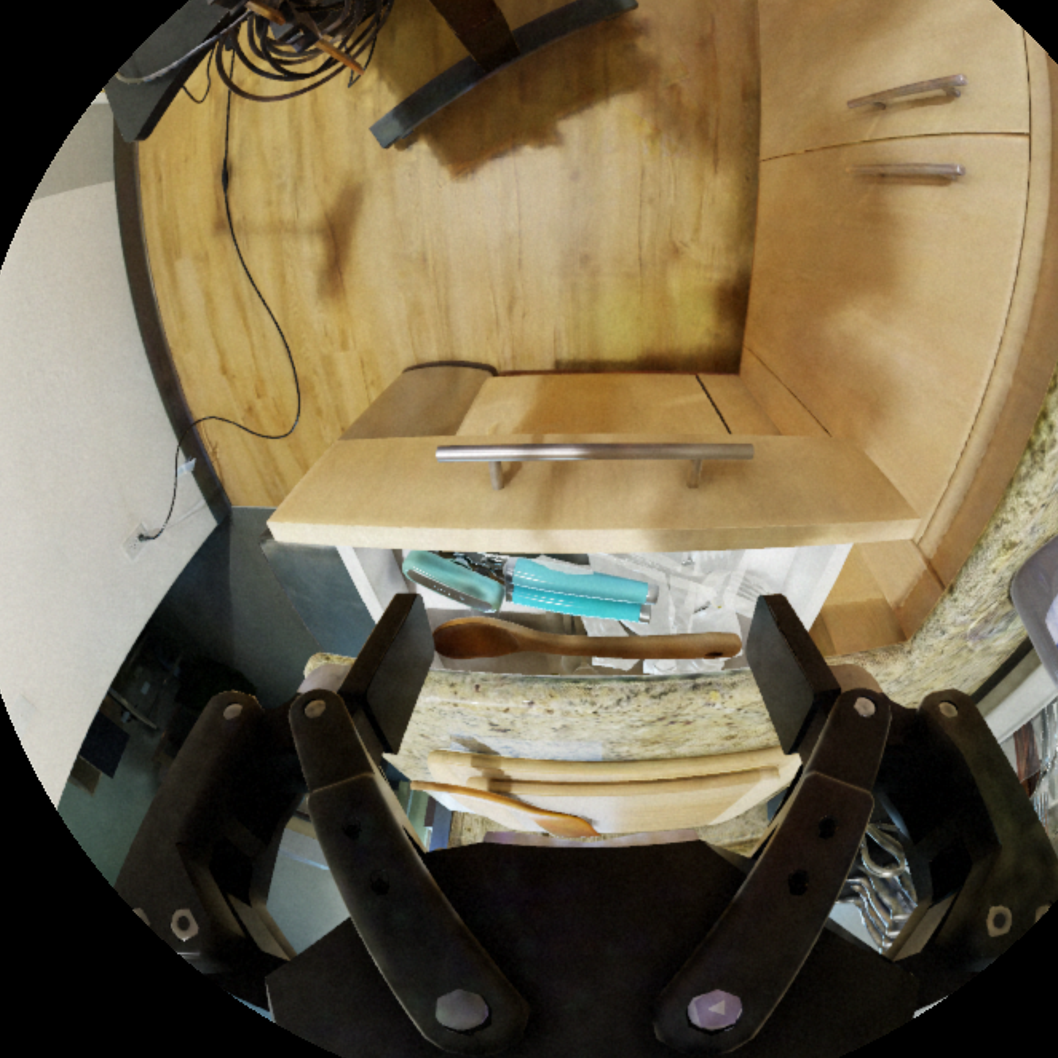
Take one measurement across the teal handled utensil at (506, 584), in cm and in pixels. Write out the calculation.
Physical size: about 20.8 cm
Endpoints: (403, 571), (655, 604)
Size in pixels = sqrt((655 - 403)^2 + (604 - 571)^2) = 254 px
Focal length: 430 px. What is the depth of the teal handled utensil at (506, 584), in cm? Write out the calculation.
Depth = focal length * physical size / size in pixels = 430 * 20.8 / 254 = 35.2 cm
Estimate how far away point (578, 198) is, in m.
0.788
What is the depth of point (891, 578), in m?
0.394
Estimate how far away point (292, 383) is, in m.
1.018
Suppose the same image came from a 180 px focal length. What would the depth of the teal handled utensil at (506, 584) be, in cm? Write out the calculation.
Depth = focal length * physical size / size in pixels = 180 * 20.8 / 254 = 14.7 cm
